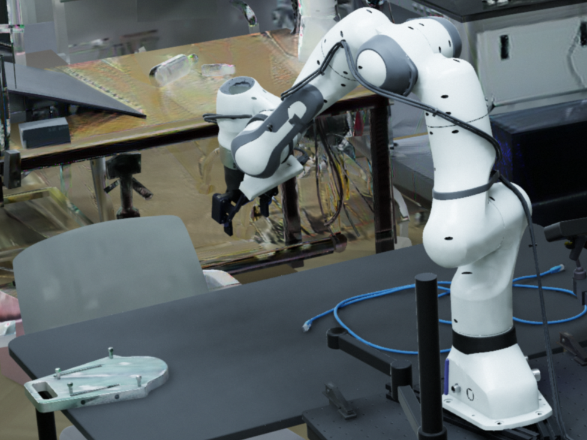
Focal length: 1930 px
lens-to-blue cord seen at (x=339, y=306) distance ... 4.1 m
distance from the pale board seen at (x=86, y=385) to the blue cord seen at (x=339, y=306) ... 0.6 m
the spot at pixel (x=27, y=307) → the spot at pixel (x=395, y=376) length ... 1.3 m
camera depth of the pale board seen at (x=86, y=385) ... 3.8 m
measured depth of the spot at pixel (x=223, y=366) ... 3.9 m
the spot at pixel (x=392, y=383) distance from lens ... 3.3 m
